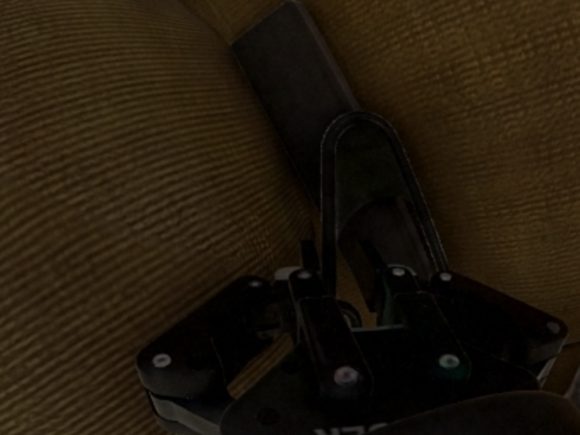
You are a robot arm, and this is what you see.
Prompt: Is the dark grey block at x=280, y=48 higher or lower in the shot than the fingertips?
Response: higher

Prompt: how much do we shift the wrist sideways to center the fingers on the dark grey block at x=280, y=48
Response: left by 1.0in

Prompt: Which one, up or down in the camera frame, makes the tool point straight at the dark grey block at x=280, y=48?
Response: up

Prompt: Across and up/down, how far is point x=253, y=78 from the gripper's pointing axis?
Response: left by 1.6in, up by 3.6in

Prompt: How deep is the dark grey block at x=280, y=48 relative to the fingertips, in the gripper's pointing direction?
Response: 1.2in

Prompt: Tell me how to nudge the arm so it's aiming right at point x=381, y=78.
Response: right by 1.1in, up by 3.6in

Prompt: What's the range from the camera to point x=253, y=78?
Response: 7.2in

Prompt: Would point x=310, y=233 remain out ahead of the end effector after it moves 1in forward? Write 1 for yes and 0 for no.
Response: 1

